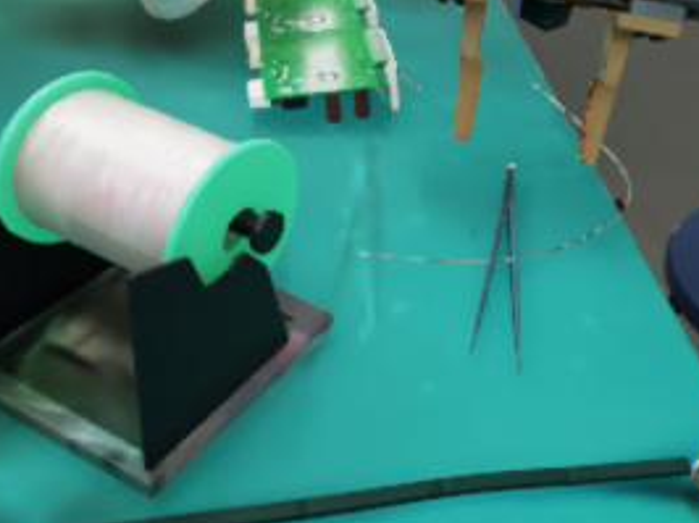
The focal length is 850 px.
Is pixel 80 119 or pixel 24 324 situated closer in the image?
pixel 80 119

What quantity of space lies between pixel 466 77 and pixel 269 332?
13.4 centimetres

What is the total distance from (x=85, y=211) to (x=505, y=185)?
198 millimetres

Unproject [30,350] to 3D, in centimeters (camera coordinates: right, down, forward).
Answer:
(-10.1, 2.7, 31.2)

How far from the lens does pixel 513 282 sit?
34.5 centimetres

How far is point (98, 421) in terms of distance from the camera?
0.29 meters

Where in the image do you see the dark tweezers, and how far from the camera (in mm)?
(511,187), 395 mm

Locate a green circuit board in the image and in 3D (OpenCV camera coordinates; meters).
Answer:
(324, 6), at (-0.014, -0.150, 0.501)

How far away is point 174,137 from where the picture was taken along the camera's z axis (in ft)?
0.87

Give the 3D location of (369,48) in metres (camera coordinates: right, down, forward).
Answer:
(0.011, -0.115, 0.456)

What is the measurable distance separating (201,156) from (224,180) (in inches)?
0.48

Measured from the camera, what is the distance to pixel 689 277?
32.72 inches

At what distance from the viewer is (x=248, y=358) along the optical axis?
294 millimetres

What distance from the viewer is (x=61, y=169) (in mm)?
268

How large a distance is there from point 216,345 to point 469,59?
0.518 feet

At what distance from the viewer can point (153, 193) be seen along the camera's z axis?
0.839ft

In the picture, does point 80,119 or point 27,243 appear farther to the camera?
point 27,243

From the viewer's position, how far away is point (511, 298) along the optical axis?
34.7cm

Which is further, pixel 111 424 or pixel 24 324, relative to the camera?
pixel 24 324

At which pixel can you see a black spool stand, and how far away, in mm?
[143, 382], 249 mm
